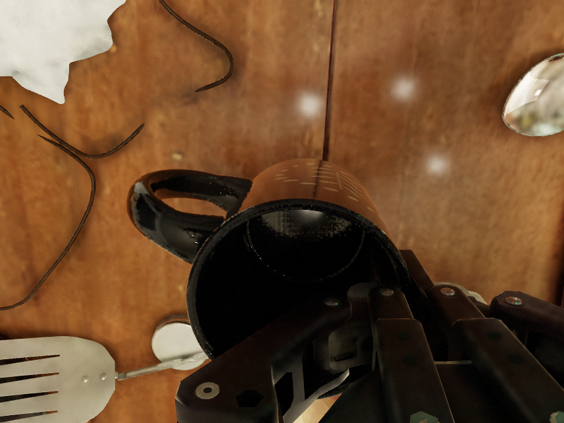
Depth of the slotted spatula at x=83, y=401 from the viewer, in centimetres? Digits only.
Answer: 28.2
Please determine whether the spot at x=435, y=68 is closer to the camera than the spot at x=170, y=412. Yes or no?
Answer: Yes.
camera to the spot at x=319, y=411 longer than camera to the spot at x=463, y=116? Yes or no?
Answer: Yes.
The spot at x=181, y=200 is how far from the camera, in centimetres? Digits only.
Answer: 26.7
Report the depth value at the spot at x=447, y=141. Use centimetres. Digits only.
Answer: 24.2
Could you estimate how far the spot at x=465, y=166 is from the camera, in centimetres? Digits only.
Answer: 24.6
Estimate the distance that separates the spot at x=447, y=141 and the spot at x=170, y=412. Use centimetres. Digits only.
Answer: 30.1
